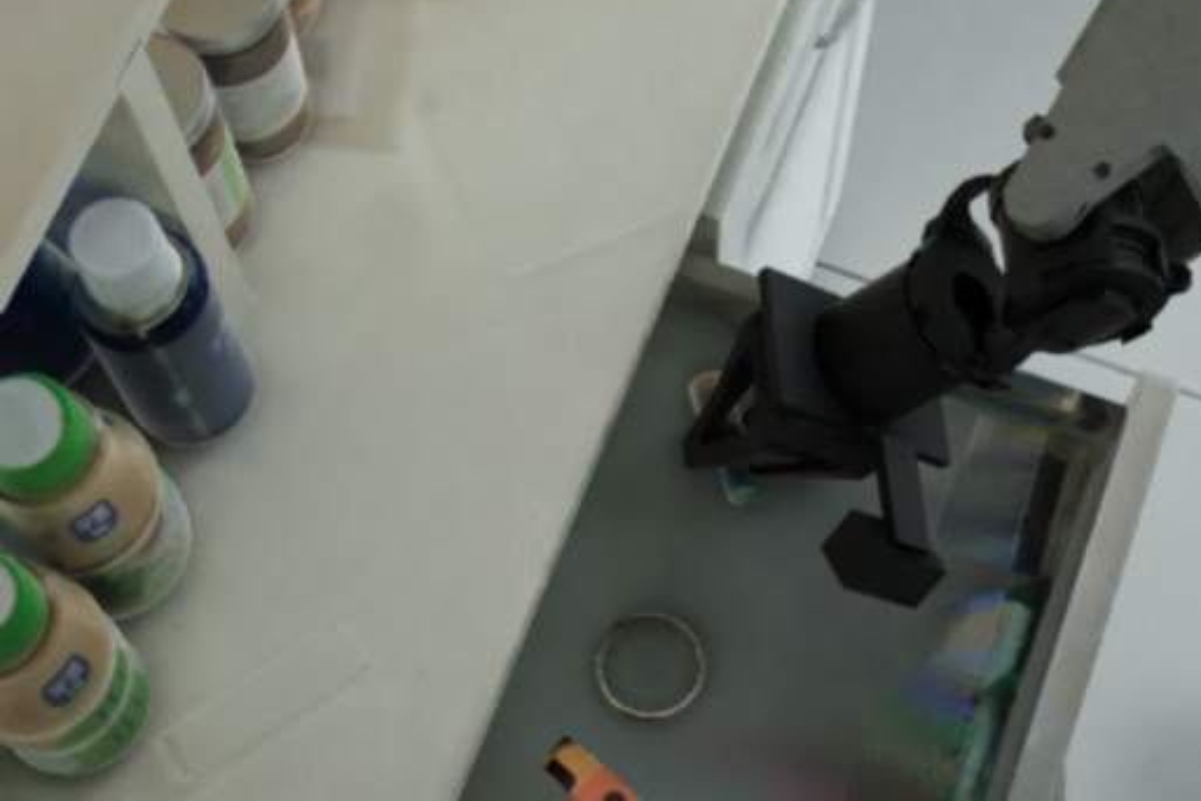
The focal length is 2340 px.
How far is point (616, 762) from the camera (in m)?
1.015
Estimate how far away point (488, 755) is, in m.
1.014
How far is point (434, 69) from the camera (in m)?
1.073
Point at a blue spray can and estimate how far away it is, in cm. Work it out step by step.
Pixel: (181, 378)
Opposite edges: (108, 374), (229, 315)
Span in the image = sqrt((229 - 108)**2 + (374 - 315)**2) = 135 px
True span ~ 5.2 cm
Distance from the camera = focal length * true span / span in the image = 2340 * 5.2 / 135 = 90.1 cm
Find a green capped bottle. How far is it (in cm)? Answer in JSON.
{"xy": [71, 710], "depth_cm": 85.9}
